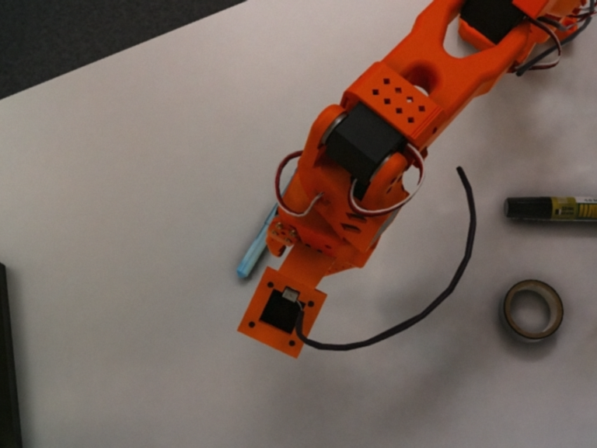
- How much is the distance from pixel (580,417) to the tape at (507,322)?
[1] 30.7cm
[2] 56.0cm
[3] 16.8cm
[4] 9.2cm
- [4]
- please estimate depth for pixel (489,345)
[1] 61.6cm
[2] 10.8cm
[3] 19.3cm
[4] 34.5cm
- [1]
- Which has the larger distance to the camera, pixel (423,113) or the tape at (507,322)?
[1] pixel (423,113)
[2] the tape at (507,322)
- [2]
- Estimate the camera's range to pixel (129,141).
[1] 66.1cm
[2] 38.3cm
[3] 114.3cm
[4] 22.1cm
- [1]
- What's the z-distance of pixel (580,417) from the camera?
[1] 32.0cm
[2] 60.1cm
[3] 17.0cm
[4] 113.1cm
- [2]
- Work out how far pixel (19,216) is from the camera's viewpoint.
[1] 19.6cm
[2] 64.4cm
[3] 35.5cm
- [2]
